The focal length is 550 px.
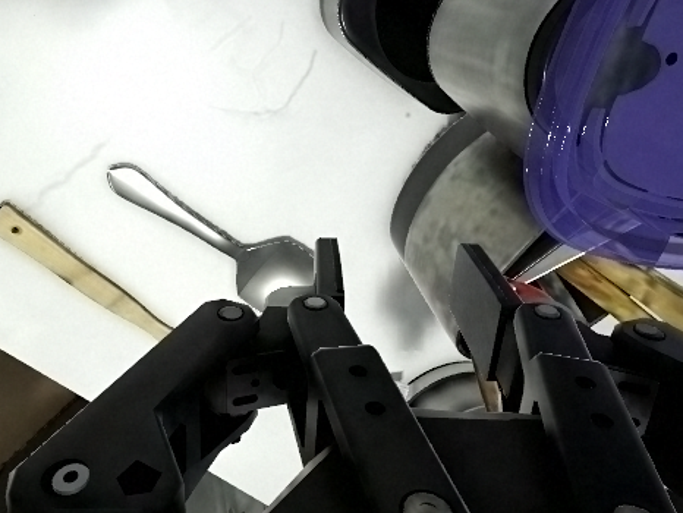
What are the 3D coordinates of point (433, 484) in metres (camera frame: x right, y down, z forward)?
(0.011, 0.029, 0.076)

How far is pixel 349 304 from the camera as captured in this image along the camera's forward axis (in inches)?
21.62

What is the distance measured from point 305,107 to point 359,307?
21.2 centimetres

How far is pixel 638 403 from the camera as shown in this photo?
4.87 inches

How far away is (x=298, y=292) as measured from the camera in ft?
0.450

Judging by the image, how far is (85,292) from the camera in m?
0.438

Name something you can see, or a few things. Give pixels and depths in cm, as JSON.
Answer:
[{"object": "wooden utensil", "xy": [103, 289], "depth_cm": 44.3}, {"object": "metal utensil", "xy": [290, 266], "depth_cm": 49.8}]

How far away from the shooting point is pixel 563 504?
0.277 ft

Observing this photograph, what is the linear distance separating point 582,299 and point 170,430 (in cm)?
41.2

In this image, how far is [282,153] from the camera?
0.445m

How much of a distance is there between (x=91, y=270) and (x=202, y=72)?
18.4 cm

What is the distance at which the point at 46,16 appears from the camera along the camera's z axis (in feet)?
1.101

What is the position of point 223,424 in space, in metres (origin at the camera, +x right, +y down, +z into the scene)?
(-0.026, 0.035, 0.120)

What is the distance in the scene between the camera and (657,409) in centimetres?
12.5

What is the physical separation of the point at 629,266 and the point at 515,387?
32.3 cm
